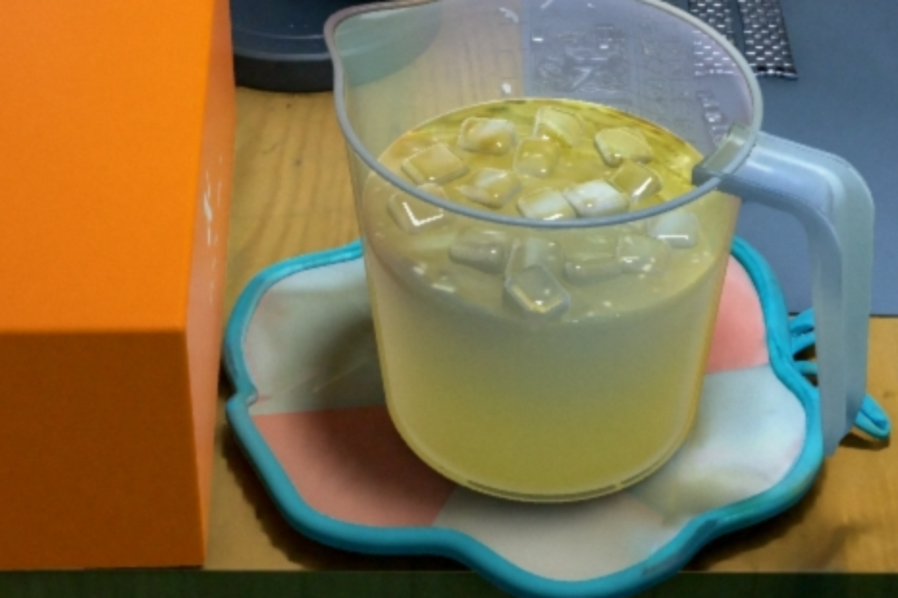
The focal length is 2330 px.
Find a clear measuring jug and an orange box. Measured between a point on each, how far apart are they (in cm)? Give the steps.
Clear measuring jug: at (501, 342), depth ≈ 66.6 cm
Orange box: at (31, 280), depth ≈ 65.5 cm
Difference across the image ≈ 13.4 cm
Depth difference = 66.6 - 65.5 = 1.1 cm
Distance = √(difference across the image² + depth difference²) = √(13.4² + 1.1²) = 13.4 cm
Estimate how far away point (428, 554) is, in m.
0.709
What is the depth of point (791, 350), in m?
0.769
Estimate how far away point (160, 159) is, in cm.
70.2
